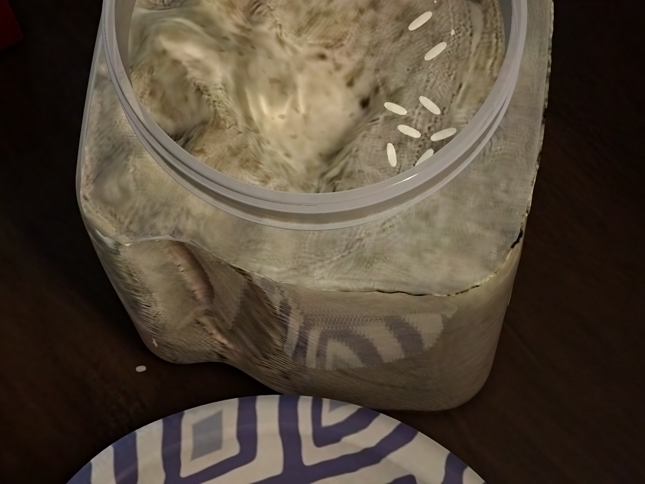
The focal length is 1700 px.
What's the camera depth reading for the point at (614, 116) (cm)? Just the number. 50.5
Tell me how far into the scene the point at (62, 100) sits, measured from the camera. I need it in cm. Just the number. 51.2
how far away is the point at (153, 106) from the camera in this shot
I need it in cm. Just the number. 38.0
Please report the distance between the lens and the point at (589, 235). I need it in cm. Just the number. 49.4
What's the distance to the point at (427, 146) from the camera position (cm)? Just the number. 37.9
